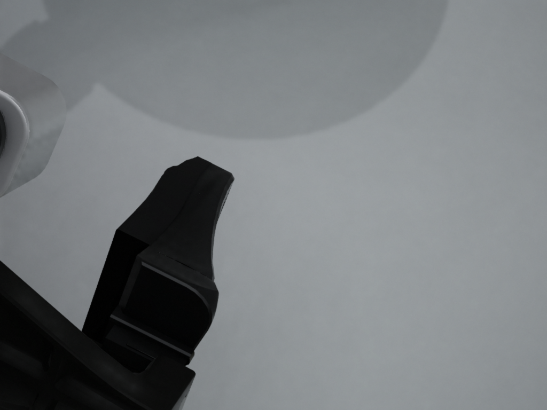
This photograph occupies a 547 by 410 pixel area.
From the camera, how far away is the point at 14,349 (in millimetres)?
507

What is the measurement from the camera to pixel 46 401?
50.6cm

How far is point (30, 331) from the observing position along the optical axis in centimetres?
50.3

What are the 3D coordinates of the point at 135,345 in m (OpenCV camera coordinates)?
(-0.033, 0.034, 0.511)

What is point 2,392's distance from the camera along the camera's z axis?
0.518 metres

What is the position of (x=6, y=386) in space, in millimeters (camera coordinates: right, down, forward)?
(-64, 44, 516)

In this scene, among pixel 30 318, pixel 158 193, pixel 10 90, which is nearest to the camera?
pixel 10 90

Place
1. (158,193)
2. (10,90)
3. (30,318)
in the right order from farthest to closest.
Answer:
1. (158,193)
2. (30,318)
3. (10,90)

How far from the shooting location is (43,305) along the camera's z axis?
0.498 metres

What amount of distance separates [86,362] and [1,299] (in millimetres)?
24

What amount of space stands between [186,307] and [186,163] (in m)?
0.066

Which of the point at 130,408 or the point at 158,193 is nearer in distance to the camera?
the point at 130,408

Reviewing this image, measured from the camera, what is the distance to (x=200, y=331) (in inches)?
20.08

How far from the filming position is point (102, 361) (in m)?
0.499

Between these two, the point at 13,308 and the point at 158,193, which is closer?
the point at 13,308

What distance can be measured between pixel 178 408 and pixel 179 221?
0.171 feet

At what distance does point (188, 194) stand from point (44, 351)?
0.067 metres

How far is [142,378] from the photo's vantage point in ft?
1.648

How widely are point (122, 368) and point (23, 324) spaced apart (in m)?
0.026

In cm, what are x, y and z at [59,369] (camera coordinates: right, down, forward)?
(-5.0, 3.9, 50.0)

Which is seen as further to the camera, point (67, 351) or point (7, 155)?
point (67, 351)

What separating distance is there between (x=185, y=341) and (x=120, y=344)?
0.016 metres

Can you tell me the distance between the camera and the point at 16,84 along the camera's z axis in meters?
0.442
